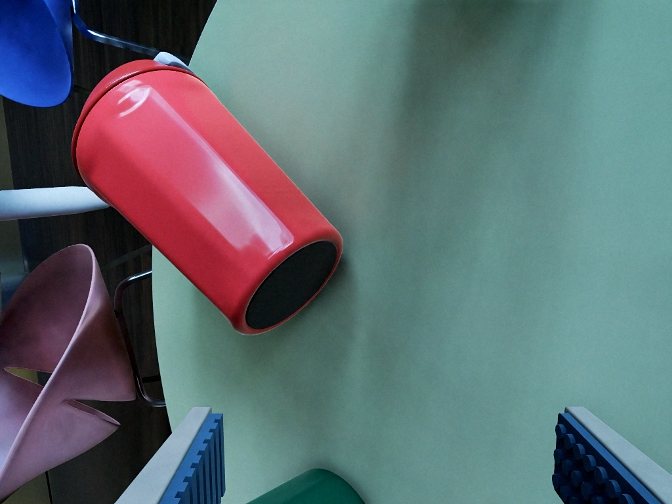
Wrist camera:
How far away from the viewer does the red tumbler at 202,219 sit? Reply in plain English.
Answer:
Estimated at 0.20 metres.
What distance is point 354,93 from the camera at? Reply in plain English.
Answer:
About 0.22 metres from the camera.
Say the depth of the pink chair at 71,285. Reply in plain English.
Answer:
Close to 1.29 metres.
Between point 111,150 and point 60,455, which is further from where the shot was taken? Reply in plain English.
Answer:
My answer is point 60,455.
Find the distance between point 509,333 and the camera. Reply in plain English.
Answer:
0.19 metres or so.
whats closer to the camera point 525,241 or point 410,349
Reply in plain English.
Answer:
Point 525,241 is closer to the camera.
Range to point 388,122? Reply in plain English.
Answer:
0.21 metres.
In three-dimensional space, how far apart are the pink chair at 71,285 and the red tumbler at 202,219? Reply in plain English.
Answer:
Around 1.28 metres.
